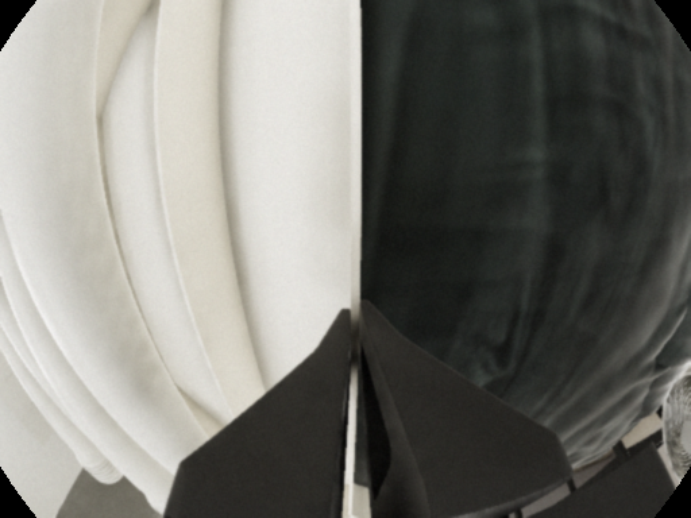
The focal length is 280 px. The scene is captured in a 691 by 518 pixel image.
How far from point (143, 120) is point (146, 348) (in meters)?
0.099

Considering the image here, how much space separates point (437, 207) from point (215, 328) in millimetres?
100

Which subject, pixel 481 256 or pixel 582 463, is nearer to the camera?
pixel 481 256

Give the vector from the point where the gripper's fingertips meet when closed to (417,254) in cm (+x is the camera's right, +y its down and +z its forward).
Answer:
(2.6, -2.3, 1.4)

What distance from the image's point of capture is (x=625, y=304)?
0.113m

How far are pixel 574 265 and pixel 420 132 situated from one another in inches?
3.98

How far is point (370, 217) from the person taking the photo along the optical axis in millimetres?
107

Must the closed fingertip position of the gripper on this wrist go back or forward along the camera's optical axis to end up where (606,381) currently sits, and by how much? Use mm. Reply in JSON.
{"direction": "forward", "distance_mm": 47}

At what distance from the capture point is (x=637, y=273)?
0.104 metres

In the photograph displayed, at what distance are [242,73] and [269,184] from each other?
47 millimetres

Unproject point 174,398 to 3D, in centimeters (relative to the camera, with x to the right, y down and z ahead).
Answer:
(-6.9, 5.6, 8.7)

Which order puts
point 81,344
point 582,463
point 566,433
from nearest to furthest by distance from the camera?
point 81,344 → point 566,433 → point 582,463

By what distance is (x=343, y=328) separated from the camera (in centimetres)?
7.3

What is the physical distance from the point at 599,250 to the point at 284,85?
0.168m

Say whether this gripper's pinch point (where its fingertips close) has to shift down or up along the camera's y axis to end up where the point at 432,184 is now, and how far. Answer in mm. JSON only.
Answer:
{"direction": "up", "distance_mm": 49}

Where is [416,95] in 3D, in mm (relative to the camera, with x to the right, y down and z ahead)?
(26, -60, 87)

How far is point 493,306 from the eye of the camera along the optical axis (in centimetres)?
11.9

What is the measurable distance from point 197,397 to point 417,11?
25.5 cm

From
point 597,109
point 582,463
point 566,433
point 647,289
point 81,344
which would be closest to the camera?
point 81,344

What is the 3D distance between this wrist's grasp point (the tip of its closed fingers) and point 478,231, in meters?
0.061

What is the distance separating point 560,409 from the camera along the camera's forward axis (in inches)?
6.12

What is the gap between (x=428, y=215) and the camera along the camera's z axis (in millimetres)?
104

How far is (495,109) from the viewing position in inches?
3.31

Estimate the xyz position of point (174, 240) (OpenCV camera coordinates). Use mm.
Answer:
(-53, -6, 75)

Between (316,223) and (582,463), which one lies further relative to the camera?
(582,463)

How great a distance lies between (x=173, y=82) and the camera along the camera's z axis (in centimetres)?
6.2

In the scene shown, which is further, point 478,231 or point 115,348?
point 478,231
